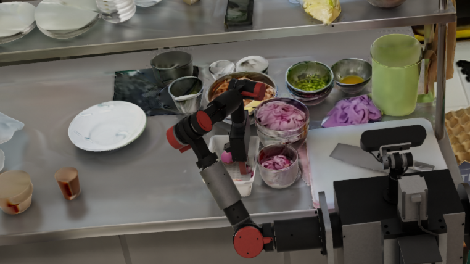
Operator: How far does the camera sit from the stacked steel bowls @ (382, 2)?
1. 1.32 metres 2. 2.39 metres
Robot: 2
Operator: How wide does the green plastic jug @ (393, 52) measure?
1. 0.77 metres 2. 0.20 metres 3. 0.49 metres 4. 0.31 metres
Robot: 2
